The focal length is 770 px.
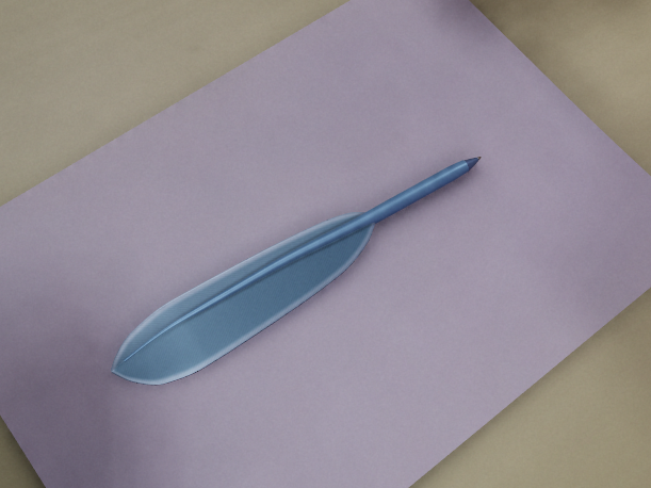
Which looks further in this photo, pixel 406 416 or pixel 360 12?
pixel 360 12

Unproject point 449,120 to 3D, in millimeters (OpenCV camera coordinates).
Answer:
(57, -57, 359)

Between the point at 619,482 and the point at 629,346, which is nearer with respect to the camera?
the point at 619,482

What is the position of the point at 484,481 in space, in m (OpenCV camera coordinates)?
(0.061, 0.090, 0.295)

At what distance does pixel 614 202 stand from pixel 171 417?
21.3 centimetres

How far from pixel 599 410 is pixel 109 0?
0.956 feet

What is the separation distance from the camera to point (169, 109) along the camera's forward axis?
1.149 feet

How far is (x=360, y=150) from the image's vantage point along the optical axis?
1.144ft

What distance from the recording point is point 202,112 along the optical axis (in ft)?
1.15

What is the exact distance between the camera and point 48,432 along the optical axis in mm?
287

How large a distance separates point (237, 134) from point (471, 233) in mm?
113

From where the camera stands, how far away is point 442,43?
1.240ft

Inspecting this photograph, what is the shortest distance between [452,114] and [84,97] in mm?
169

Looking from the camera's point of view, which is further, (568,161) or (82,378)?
(568,161)

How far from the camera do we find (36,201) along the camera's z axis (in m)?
0.33

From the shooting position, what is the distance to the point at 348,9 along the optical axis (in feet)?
1.25

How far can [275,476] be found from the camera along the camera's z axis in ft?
0.94
